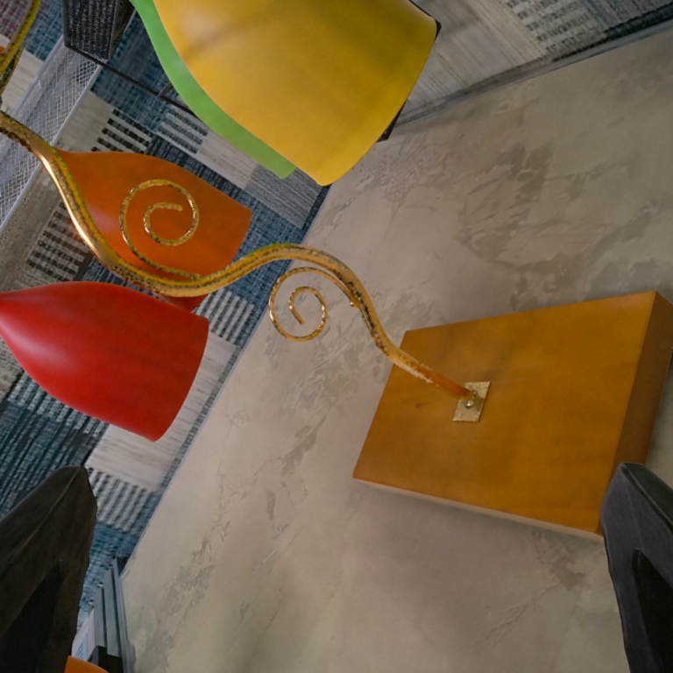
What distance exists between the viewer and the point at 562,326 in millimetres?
345

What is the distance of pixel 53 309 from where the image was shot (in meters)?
0.340

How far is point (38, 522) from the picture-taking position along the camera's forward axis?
0.091m

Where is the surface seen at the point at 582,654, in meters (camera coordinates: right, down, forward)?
(0.106, 0.137, 0.272)

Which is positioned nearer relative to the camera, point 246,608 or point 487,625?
point 487,625

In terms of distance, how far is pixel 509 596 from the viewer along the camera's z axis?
318 mm

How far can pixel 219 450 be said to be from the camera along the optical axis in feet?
2.565

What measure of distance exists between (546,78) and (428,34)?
0.332 meters

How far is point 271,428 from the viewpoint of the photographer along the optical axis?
0.678 metres

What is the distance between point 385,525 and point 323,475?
0.369 feet

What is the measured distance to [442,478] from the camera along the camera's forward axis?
0.370 metres

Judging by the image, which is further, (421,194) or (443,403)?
(421,194)

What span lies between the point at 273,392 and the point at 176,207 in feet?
1.433

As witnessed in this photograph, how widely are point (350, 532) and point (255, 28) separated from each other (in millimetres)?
349

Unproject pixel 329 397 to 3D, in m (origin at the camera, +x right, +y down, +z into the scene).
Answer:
(-0.006, 0.057, 0.594)

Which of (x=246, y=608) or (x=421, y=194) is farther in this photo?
(x=421, y=194)

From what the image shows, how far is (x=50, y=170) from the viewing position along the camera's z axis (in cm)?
28.0

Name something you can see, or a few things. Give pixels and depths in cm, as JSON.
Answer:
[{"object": "white wire basket", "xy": [35, 82], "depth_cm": 73.8}, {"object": "red wine glass", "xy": [122, 362], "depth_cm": 34.2}, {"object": "black mesh shelf organizer", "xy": [122, 8], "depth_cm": 61.6}, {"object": "wine glass rack", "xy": [436, 436], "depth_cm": 39.3}]
